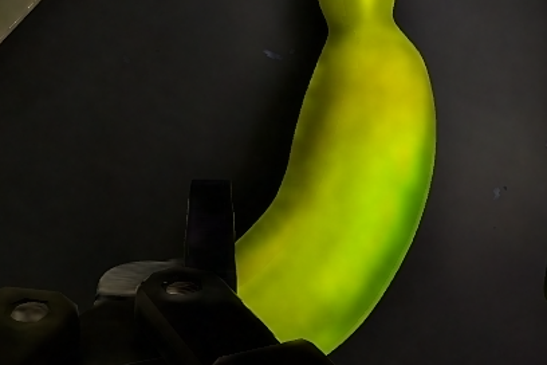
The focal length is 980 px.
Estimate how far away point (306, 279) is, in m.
0.178
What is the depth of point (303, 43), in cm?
20.5
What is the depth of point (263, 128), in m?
0.207
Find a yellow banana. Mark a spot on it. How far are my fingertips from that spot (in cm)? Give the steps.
Where the fingertips would meet: pixel (384, 222), depth ≈ 17.3 cm
Yellow banana: pixel (385, 172), depth ≈ 17.6 cm
Ahead = object depth − fingertip depth = 17.6 − 17.3 = 0.3 cm
Right of the fingertips ≈ 0.1 cm
Down from the fingertips ≈ -0.9 cm
Distance = √(ahead² + right² + down²) = √(0.3² + 0.1² + (-0.9)²) = 1.0 cm
